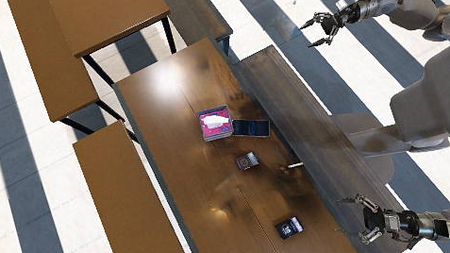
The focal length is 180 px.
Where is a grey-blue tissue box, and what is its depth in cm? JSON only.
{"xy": [221, 109], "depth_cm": 82.9}
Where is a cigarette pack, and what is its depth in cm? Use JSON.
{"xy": [285, 229], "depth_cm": 73.3}
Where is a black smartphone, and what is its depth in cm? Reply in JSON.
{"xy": [243, 130], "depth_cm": 85.4}
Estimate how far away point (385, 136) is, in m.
1.11
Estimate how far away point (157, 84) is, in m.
0.95
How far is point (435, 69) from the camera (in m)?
0.60
